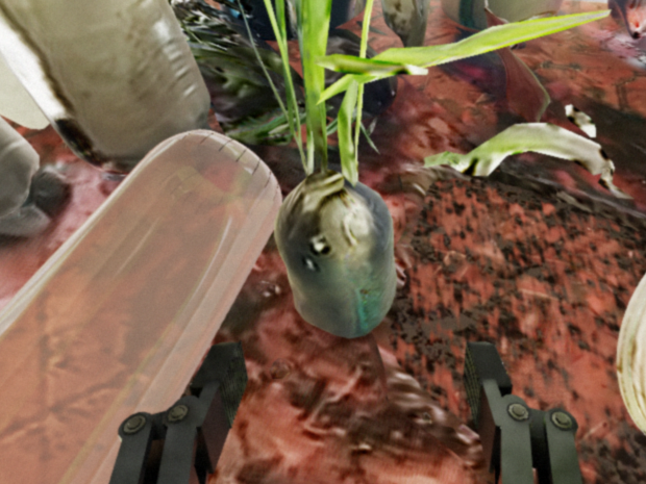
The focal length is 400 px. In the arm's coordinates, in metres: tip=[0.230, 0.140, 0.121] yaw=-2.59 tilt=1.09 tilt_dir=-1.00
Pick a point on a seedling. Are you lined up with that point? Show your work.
Seedling: at (329, 262)
Going straight down, the gripper lands at: (366, 415)
Gap right in the image ≈ -0.012 m
Gap up in the image ≈ 0.043 m
Image right, in the arm's axes = (cos(yaw), sin(yaw)) = (cos(-2.59), sin(-2.59)) = (-0.852, -0.524)
Image up, in the arm's axes = (-sin(yaw), cos(yaw)) = (0.524, -0.852)
Move = gap right · image right + gap up · image up = -0.012 · (-0.852, -0.524) + 0.043 · (0.524, -0.852) = (0.033, -0.030) m
Goal = tip + move = (0.230, 0.140) + (0.033, -0.030) = (0.263, 0.110) m
Distance to move = √(0.033² + (-0.030)²) = 0.045 m
Lined up (within 0.02 m)? 0.045 ≥ 0.02, so no
